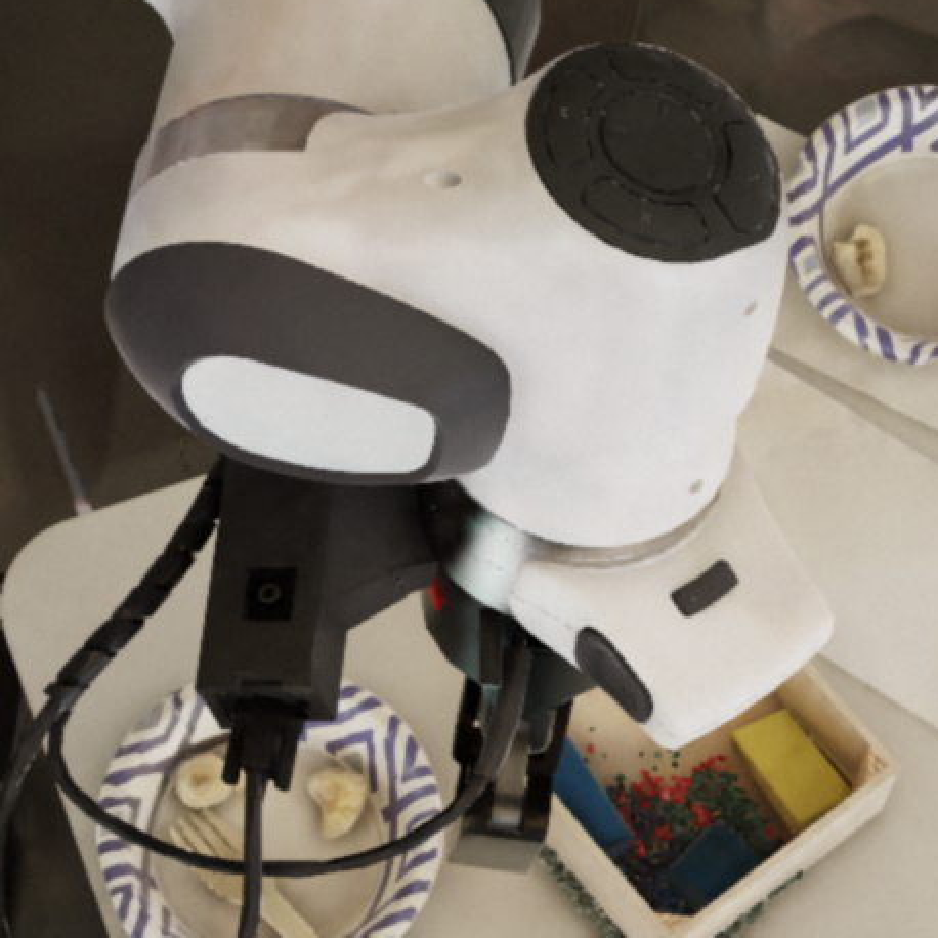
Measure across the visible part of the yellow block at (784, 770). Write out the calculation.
True size ≈ 3.2 cm
Edges: (760, 788), (817, 747)
Size in the image = √((817 − 760)² + (788 − 747)²) = 70 px
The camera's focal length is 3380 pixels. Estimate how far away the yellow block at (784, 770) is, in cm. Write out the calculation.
Distance = focal length × true size / size in the image = 3380 × 3.2 / 70 = 154.5 cm
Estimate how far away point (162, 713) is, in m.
1.492
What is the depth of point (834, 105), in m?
1.818
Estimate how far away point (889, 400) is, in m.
1.619
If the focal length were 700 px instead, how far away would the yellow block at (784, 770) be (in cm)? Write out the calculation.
Distance = focal length × true size / size in the image = 700 × 3.2 / 70 = 32.0 cm
